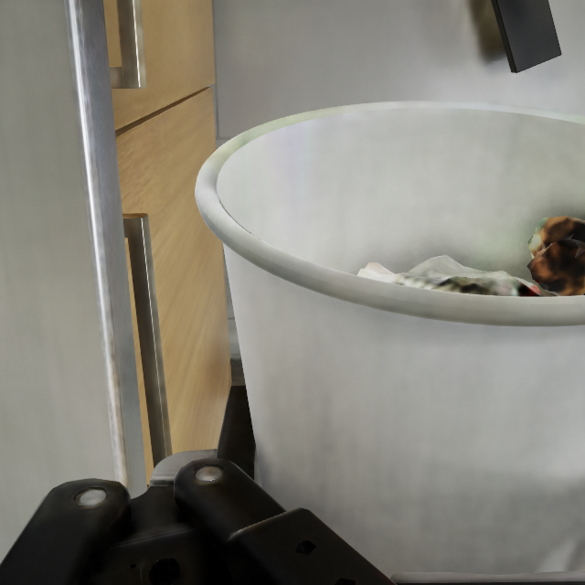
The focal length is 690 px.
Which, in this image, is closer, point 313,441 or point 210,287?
point 313,441

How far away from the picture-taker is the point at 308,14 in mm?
1018

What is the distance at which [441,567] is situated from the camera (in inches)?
4.28

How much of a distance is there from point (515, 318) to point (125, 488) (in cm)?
7.1

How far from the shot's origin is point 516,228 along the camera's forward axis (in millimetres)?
154

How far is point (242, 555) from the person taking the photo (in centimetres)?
9.4

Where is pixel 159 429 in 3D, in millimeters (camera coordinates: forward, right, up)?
(369, -71, -73)

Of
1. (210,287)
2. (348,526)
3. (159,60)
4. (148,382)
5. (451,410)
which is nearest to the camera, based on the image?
(451,410)

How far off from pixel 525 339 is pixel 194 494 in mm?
58

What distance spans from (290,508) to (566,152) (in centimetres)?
9.0

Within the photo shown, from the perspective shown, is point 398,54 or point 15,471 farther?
point 398,54

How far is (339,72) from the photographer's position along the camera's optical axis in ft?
3.431

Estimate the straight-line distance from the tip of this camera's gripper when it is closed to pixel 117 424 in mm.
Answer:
144

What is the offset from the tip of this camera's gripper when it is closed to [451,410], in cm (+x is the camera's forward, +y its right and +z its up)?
(-8.1, -0.8, 1.2)

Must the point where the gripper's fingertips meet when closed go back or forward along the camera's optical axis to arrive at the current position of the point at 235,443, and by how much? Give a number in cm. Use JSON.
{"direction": "back", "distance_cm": 3.9}

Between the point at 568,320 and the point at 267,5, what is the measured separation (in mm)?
1032

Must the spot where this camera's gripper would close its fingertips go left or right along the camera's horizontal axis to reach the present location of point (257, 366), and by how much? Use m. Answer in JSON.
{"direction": "left", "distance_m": 0.035}

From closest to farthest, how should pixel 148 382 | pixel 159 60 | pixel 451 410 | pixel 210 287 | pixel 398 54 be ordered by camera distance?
pixel 451 410
pixel 148 382
pixel 159 60
pixel 210 287
pixel 398 54

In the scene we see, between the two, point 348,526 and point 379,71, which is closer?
point 348,526

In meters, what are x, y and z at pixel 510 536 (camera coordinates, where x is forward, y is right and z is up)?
(0.104, 0.033, -0.037)

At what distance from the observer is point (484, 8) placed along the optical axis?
101.7 cm

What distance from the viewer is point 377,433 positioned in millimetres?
96

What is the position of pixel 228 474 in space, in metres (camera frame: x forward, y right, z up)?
(0.116, -0.011, -0.031)

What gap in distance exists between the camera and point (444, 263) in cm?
15.1

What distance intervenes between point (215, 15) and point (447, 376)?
1.030 m

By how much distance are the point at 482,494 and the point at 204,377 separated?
693mm

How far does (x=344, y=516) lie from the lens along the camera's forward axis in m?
0.111
